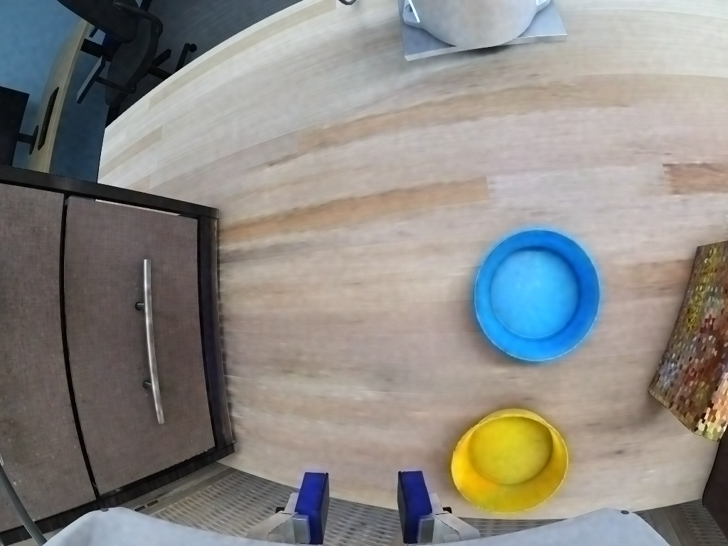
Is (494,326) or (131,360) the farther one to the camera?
(131,360)

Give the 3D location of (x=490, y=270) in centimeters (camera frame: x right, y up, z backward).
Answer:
(12.1, 0.2, -31.7)

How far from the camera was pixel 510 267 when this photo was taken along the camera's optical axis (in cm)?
32.5

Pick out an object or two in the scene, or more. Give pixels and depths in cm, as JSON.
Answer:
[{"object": "blue bowl", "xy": [547, 279], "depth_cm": 31.0}, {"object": "yellow bowl", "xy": [510, 468], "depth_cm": 31.5}]

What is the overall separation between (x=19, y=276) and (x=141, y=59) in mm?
1619

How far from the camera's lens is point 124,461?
0.977 ft

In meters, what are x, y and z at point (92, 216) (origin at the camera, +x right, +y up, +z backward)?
(-0.301, 0.063, -0.301)

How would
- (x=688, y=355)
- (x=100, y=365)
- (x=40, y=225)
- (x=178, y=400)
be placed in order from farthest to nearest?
(x=178, y=400) → (x=100, y=365) → (x=40, y=225) → (x=688, y=355)

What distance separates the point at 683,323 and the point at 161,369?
0.59 metres

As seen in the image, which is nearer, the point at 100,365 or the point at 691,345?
the point at 691,345

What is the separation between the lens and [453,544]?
0.09 m

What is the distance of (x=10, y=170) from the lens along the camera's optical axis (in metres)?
0.20

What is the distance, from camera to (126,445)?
0.31 meters

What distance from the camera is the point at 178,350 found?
40.5 centimetres

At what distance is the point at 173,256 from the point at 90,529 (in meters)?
0.40

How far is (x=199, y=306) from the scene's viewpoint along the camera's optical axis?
17.87 inches

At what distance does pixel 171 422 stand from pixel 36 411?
0.18 meters

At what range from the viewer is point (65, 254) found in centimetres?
26.9
